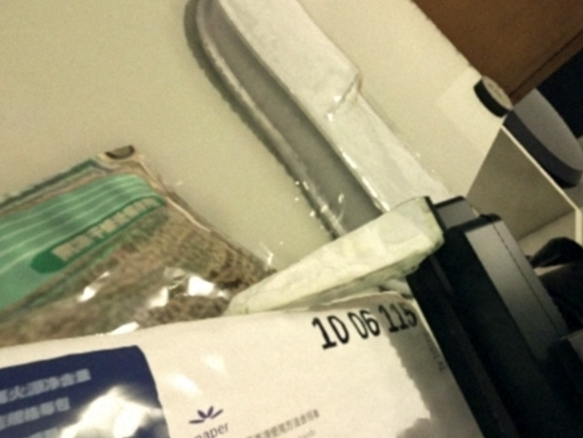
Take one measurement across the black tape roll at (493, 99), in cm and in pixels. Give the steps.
Real size ≈ 5.9 cm
Opposite edges: (477, 82), (507, 112)
Size in pixels = √((507 − 477)² + (112 − 82)²) = 42 px
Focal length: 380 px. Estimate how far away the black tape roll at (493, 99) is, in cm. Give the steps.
Distance = focal length × real size ÷ size in pixels = 380 × 5.9 ÷ 42 = 53.4 cm
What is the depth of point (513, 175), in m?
0.750
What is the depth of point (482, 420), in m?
0.135
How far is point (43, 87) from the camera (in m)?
0.176
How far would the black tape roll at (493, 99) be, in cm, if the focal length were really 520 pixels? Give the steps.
Distance = focal length × real size ÷ size in pixels = 520 × 5.9 ÷ 42 = 73.0 cm
